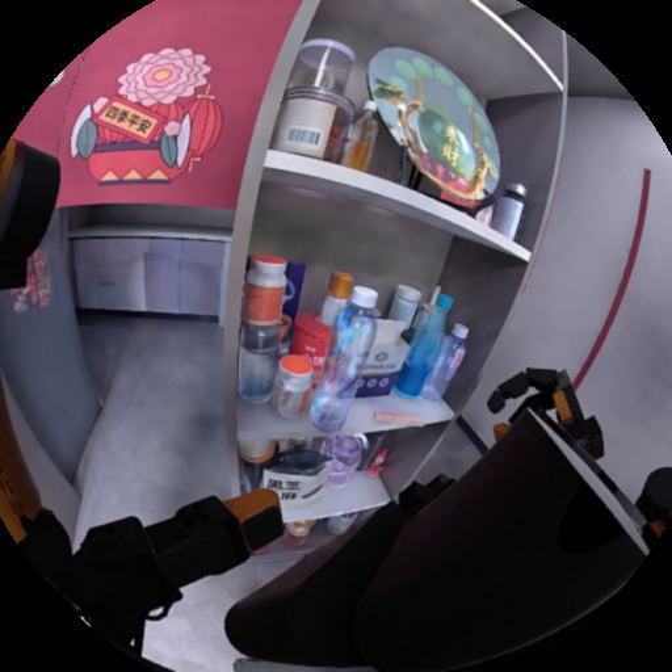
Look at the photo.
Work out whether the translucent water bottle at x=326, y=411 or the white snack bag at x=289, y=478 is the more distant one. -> The white snack bag.
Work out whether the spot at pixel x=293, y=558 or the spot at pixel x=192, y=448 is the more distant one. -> The spot at pixel x=192, y=448.
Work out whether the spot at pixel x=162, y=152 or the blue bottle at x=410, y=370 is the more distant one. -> The blue bottle at x=410, y=370.
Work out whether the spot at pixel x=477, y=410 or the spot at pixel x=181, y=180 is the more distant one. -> The spot at pixel x=477, y=410.
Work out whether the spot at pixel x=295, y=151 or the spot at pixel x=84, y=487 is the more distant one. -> The spot at pixel x=84, y=487.
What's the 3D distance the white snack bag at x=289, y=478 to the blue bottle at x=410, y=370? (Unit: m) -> About 0.370 metres.
